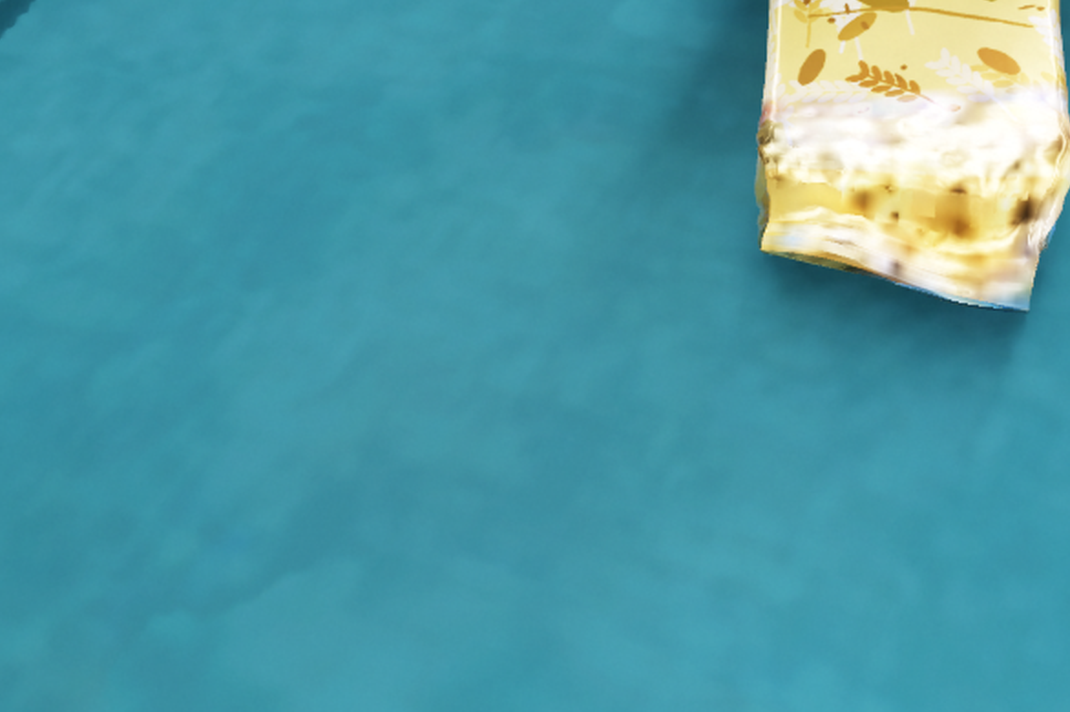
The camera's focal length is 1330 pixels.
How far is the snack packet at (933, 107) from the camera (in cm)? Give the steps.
True size ≈ 5.5 cm
Edges: (763, 95), (1069, 117)
Size in pixels = sqrt((1069 - 763)^2 + (117 - 95)^2) = 307 px
Depth = focal length * true size / size in pixels = 1330 * 5.5 / 307 = 23.8 cm
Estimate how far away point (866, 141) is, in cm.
23.9
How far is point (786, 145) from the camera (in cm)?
24.0
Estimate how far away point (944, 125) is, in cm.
23.7
